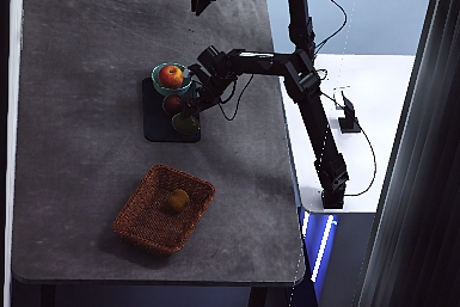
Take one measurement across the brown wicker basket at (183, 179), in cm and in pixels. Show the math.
True size ~ 20.3 cm
Edges: (133, 192), (194, 229)
Apparent size = sqrt((194 - 133)**2 + (229 - 192)**2) = 71 px
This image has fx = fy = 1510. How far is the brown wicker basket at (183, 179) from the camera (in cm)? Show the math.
Depth = focal length * true size / apparent size = 1510 * 20.3 / 71 = 431.7 cm
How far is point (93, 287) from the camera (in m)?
4.896
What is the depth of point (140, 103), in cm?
447.5
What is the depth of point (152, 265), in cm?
401.3
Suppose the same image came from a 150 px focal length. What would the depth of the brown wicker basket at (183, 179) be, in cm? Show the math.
Depth = focal length * true size / apparent size = 150 * 20.3 / 71 = 42.9 cm
